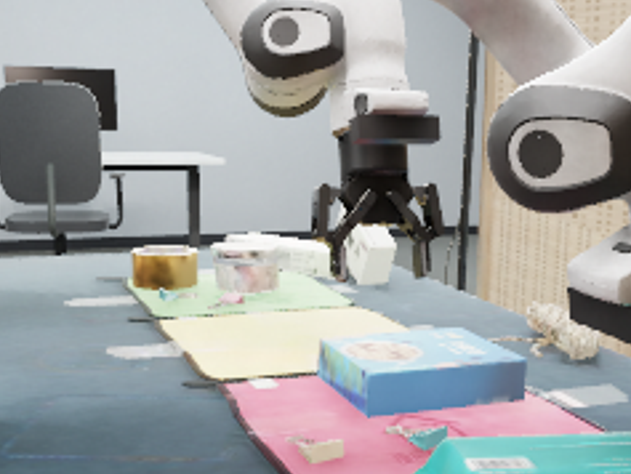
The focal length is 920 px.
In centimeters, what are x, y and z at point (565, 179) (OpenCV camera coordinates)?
(16.5, -3.7, 59.8)

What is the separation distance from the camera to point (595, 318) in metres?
0.613

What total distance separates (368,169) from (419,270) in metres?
0.126

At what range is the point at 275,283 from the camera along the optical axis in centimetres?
139.3

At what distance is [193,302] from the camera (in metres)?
1.305

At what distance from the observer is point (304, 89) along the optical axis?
1.023m

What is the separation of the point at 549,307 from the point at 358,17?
430mm

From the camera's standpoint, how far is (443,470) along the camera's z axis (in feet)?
2.060

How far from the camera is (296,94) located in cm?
103.2

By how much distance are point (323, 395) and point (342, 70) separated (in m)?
0.346

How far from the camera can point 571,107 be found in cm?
58.9

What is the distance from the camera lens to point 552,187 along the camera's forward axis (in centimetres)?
60.4

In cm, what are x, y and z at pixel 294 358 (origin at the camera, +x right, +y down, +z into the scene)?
(-2.3, 13.6, 101.4)
